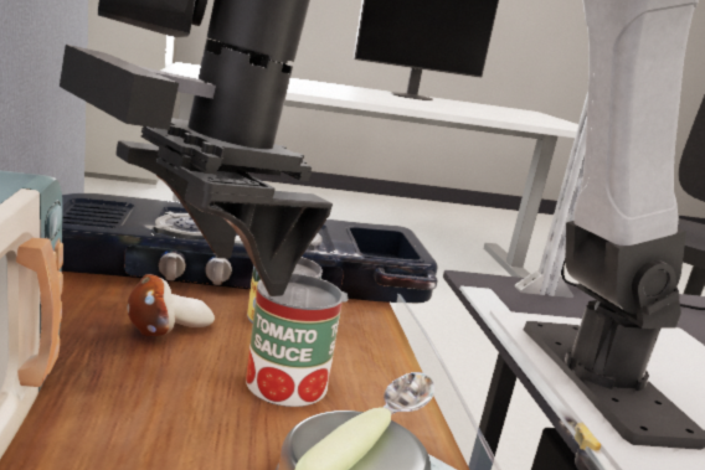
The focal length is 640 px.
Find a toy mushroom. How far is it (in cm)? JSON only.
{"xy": [147, 298], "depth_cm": 53.9}
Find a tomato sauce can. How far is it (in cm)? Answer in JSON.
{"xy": [296, 371], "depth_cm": 47.3}
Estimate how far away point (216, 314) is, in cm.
61.8
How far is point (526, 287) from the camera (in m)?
0.813
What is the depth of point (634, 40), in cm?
44.4
